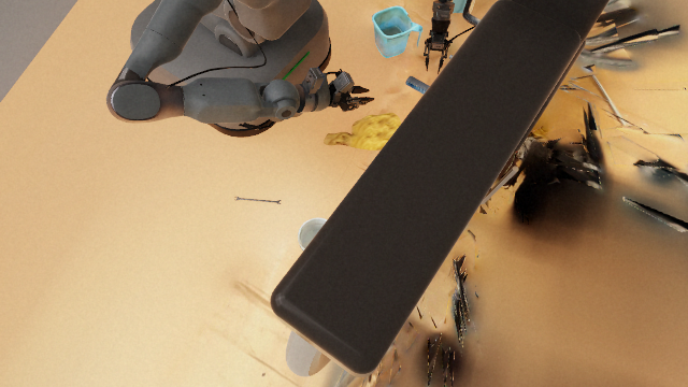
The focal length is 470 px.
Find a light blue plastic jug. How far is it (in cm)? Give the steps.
Position in the image: (398, 29)
Endpoints: (389, 7), (404, 50)
Size in the image = sqrt((404 - 389)^2 + (50 - 7)^2) = 46 px
Physical size: about 17.3 cm
Depth = focal length * physical size / size in the image = 470 * 17.3 / 46 = 176.8 cm
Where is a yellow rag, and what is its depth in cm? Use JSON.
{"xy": [377, 130], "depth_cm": 173.8}
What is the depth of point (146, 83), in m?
1.020
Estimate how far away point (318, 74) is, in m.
1.199
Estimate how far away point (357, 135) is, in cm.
173.9
